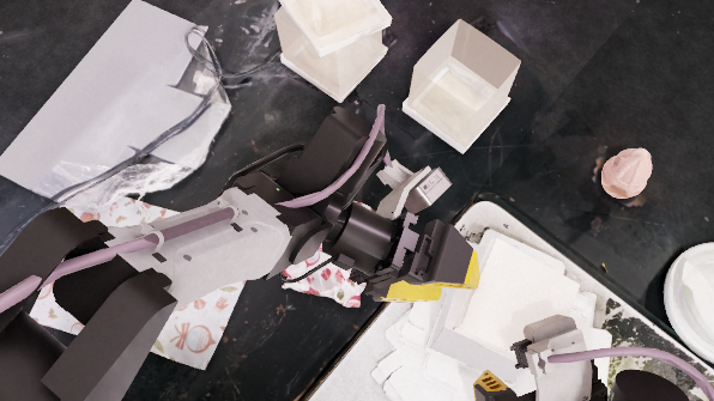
Is the spot at pixel (133, 186) more than 21 inches from where the picture was taken? Answer: yes
I'd like the distance from the camera to the grey plastic packaging at (152, 58). Answer: around 38.9 inches
Give me the depth of the spot at pixel (629, 371). Answer: around 23.4 inches
Depth of the flat white cardboard at (433, 395) from the viewer? Answer: around 31.9 inches
Can you estimate how far the spot at pixel (575, 287) is from the spot at pixel (61, 108)? Answer: around 25.8 inches
Next: the spot at pixel (442, 304) or the spot at pixel (61, 108), which is closer to the camera? Answer: the spot at pixel (442, 304)
What's the depth of the clear box at (467, 125) in this frame? Answer: around 35.4 inches
So how far is the flat white cardboard at (433, 395) from the clear box at (467, 125)? Answer: around 12.5 inches
